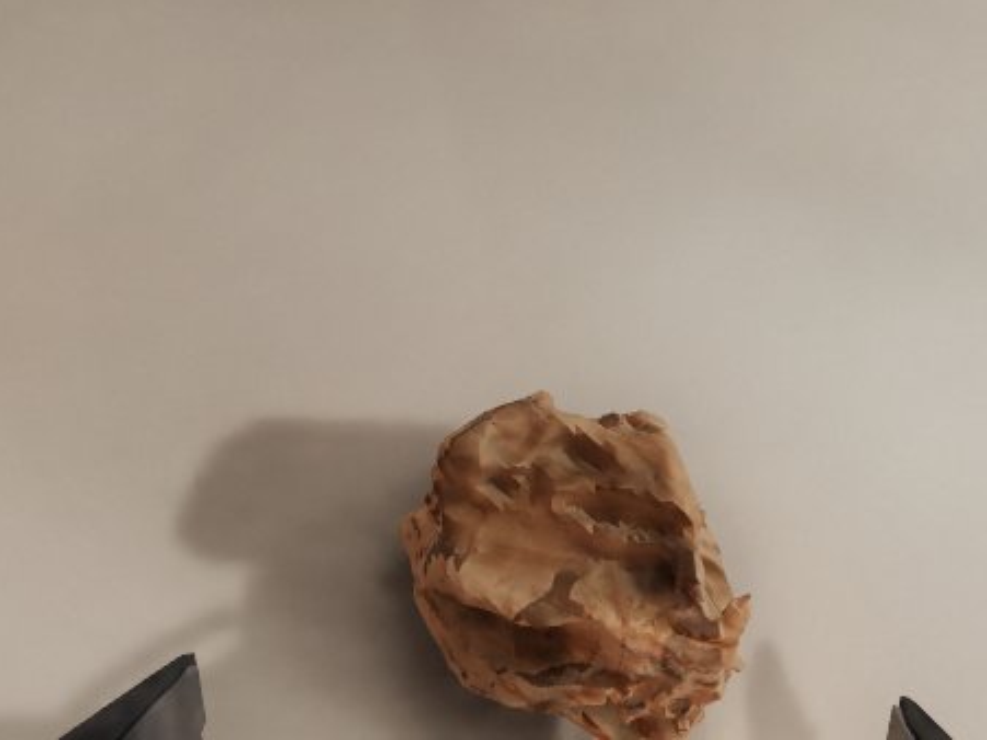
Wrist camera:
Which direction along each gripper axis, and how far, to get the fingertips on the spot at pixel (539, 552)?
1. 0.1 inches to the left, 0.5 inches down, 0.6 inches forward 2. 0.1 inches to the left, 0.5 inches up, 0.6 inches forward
2
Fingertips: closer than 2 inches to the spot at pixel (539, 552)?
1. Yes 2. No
1
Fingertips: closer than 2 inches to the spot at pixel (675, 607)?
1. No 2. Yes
2
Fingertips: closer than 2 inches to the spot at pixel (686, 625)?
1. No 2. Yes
2
